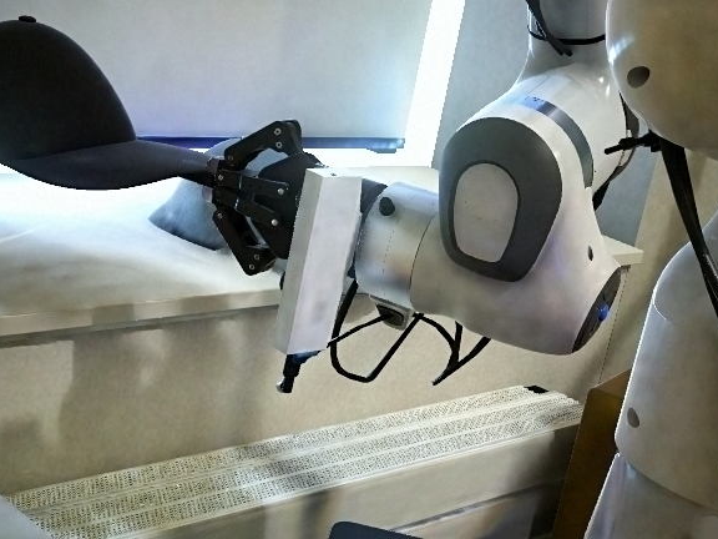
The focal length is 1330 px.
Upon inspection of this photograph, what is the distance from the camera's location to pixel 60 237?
1319 millimetres

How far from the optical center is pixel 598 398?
1.476 meters

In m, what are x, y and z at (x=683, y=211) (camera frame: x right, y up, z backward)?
(0.124, 0.022, -0.510)

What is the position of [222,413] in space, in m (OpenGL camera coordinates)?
(-0.136, -0.144, -1.329)

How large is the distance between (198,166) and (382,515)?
0.469m

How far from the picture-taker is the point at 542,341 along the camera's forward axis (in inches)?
36.29

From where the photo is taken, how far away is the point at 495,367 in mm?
1628

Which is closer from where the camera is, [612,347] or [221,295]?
[221,295]

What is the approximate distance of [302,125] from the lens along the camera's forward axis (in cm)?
178.4

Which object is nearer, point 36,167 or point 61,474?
point 36,167

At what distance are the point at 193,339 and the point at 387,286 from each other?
357mm

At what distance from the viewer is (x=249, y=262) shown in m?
1.040

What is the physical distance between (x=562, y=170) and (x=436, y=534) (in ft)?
2.179

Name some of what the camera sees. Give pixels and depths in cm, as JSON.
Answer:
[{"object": "dark cap", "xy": [18, 102], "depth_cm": 105.2}]

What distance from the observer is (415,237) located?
3.097 feet

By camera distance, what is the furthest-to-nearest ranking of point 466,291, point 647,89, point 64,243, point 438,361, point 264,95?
point 264,95 → point 438,361 → point 64,243 → point 466,291 → point 647,89

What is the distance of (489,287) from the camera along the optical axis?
920mm

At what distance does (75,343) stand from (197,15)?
575 millimetres
